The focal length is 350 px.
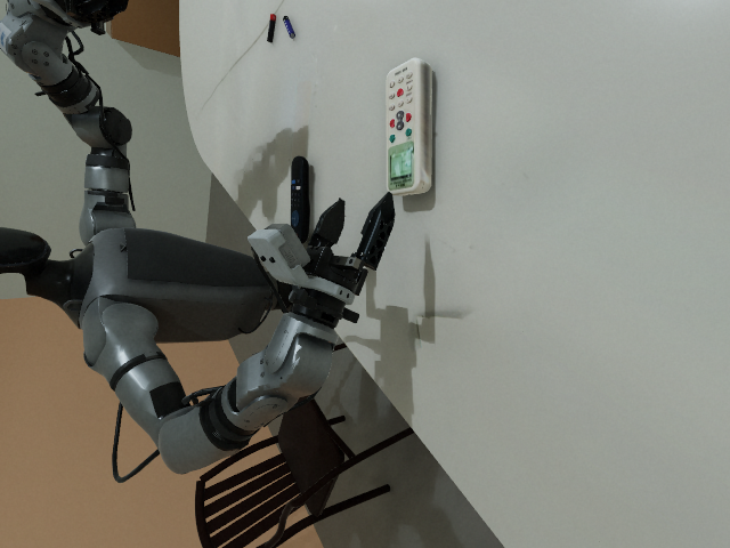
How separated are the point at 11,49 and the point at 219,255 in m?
0.39

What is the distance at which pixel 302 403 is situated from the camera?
407mm

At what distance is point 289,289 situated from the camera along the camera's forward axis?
29.95 inches

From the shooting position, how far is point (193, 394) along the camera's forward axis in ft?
1.35

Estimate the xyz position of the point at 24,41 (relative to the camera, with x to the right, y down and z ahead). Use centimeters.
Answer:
(-46.0, -31.4, 47.5)

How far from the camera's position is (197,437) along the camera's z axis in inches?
14.47

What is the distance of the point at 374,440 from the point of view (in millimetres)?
1787

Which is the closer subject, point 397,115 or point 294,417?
point 397,115

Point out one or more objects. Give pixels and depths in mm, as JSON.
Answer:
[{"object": "black remote control", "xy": [302, 222], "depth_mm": 559}, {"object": "dark brown armchair", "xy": [324, 452], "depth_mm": 1332}, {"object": "white remote control", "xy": [408, 120], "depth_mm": 356}]

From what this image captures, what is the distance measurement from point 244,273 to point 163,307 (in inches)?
6.17

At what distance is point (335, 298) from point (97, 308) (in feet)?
1.17

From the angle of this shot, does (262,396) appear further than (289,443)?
No

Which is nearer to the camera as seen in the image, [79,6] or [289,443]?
[79,6]

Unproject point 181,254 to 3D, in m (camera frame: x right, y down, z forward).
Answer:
(-0.312, -0.034, 0.598)

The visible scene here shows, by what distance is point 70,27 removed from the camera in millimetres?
485

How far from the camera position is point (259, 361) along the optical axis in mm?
352

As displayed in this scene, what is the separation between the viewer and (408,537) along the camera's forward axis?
5.358 ft

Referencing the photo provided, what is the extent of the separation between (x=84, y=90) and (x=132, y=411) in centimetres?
50.5
